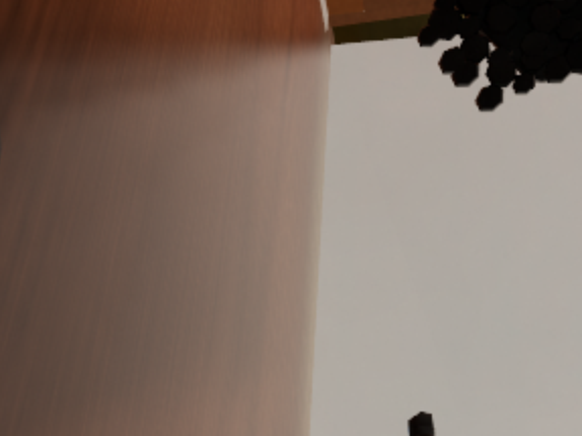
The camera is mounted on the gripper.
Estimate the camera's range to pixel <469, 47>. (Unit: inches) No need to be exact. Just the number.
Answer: 5
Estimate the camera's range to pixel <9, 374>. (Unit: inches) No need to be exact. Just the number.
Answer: 9
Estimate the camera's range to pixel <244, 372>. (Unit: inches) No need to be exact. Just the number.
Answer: 16
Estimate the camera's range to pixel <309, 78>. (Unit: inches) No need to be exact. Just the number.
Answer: 25
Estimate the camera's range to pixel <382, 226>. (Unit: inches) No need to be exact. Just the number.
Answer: 24
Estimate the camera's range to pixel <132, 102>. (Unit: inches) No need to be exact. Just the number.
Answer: 12
